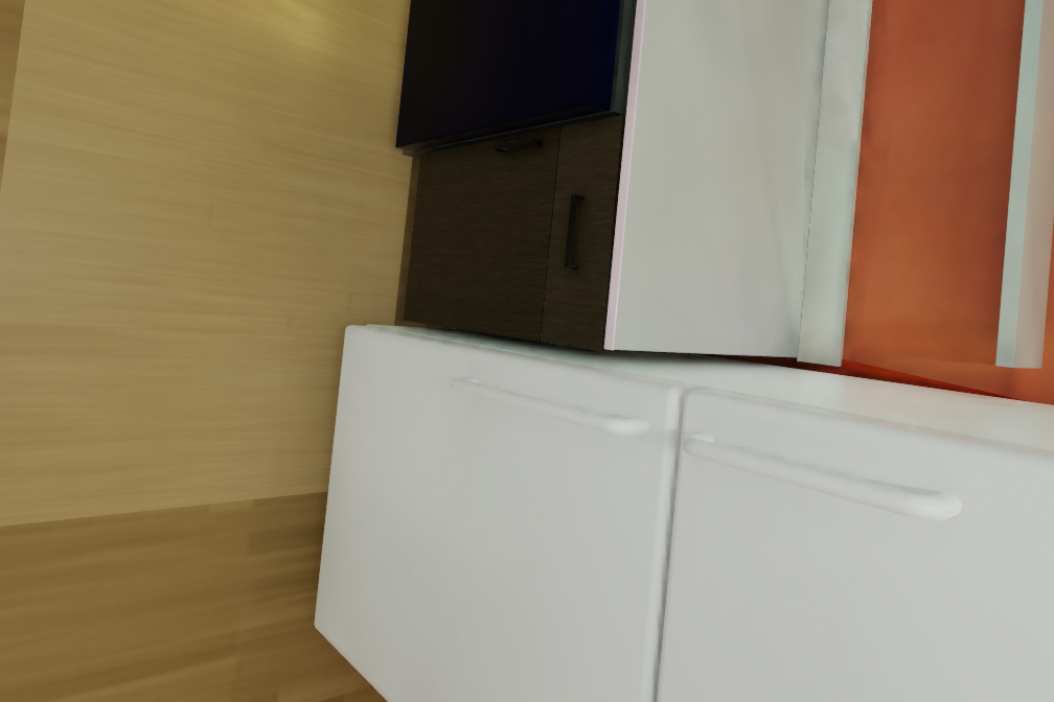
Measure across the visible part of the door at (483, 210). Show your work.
Actual size ~ 42.0 cm
Edge pixels: (471, 331), (490, 141)
Apparent size = sqrt((490 - 471)**2 + (331 - 141)**2) = 191 px
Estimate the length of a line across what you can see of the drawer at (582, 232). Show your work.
Actual size ~ 41.9 cm
Edge pixels: (574, 346), (591, 121)
Apparent size = sqrt((591 - 574)**2 + (346 - 121)**2) = 226 px
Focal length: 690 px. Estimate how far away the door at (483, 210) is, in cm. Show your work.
Depth = focal length * actual size / apparent size = 690 * 42.0 / 191 = 151.7 cm
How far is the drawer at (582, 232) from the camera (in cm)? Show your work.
Depth = focal length * actual size / apparent size = 690 * 41.9 / 226 = 127.9 cm
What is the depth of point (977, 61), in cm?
140.8
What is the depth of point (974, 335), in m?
1.366
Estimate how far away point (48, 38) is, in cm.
132.2
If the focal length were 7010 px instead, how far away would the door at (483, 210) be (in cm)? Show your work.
Depth = focal length * actual size / apparent size = 7010 * 42.0 / 191 = 1541.5 cm
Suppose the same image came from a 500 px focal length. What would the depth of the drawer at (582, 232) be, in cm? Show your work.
Depth = focal length * actual size / apparent size = 500 * 41.9 / 226 = 92.7 cm
